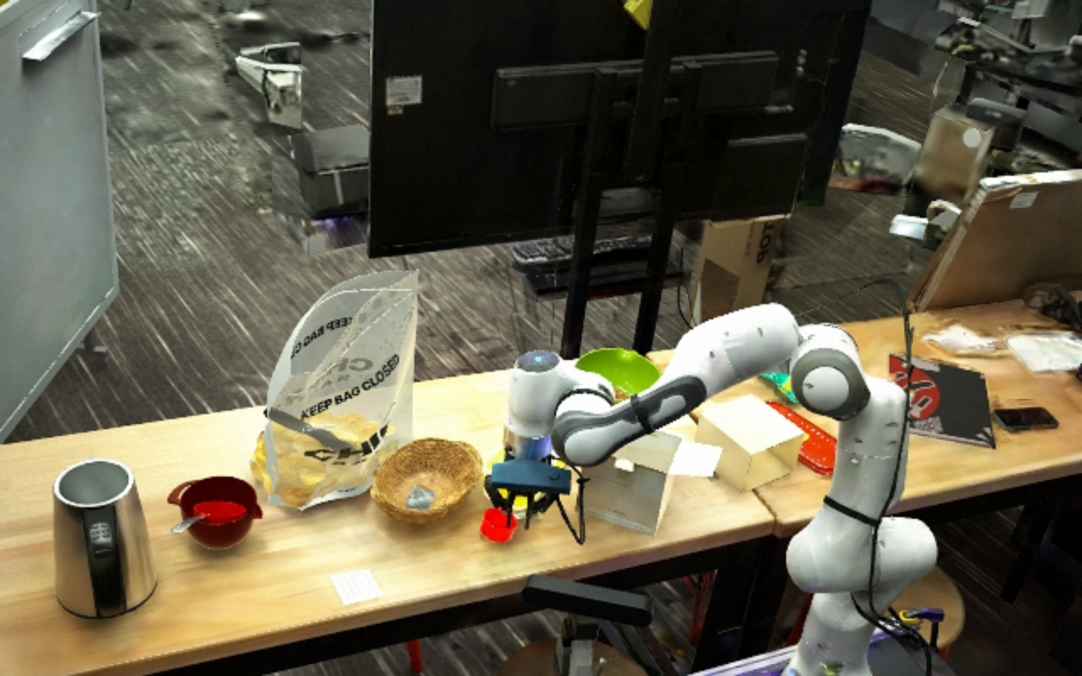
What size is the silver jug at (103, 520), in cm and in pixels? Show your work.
Actual span ≈ 24.8 cm
Edge pixels: (101, 458), (107, 618)
Span in the image = √((107 - 101)² + (618 - 458)²) = 160 px
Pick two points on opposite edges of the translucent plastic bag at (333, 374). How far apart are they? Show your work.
Actual span ≈ 39.3 cm
Edge pixels: (329, 499), (336, 285)
Span in the image = √((336 - 329)² + (499 - 285)²) = 214 px
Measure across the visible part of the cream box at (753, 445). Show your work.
Actual span ≈ 17.5 cm
Edge pixels: (734, 400), (769, 481)
Span in the image = √((769 - 734)² + (481 - 400)²) = 88 px
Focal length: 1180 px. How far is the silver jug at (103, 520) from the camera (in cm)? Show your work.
Distance from the camera = focal length · actual span / span in the image = 1180 · 24.8 / 160 = 182.9 cm
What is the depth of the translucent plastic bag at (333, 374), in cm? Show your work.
Distance from the camera = focal length · actual span / span in the image = 1180 · 39.3 / 214 = 216.7 cm
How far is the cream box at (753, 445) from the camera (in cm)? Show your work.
Distance from the camera = focal length · actual span / span in the image = 1180 · 17.5 / 88 = 234.7 cm
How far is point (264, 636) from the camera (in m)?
1.888
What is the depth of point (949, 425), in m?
2.565
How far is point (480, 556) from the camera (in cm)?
208.0
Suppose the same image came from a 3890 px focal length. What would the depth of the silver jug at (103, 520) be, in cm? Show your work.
Distance from the camera = focal length · actual span / span in the image = 3890 · 24.8 / 160 = 603.0 cm
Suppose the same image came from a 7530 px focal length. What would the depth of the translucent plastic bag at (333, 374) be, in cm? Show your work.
Distance from the camera = focal length · actual span / span in the image = 7530 · 39.3 / 214 = 1382.8 cm
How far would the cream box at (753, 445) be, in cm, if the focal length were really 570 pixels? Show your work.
Distance from the camera = focal length · actual span / span in the image = 570 · 17.5 / 88 = 113.4 cm
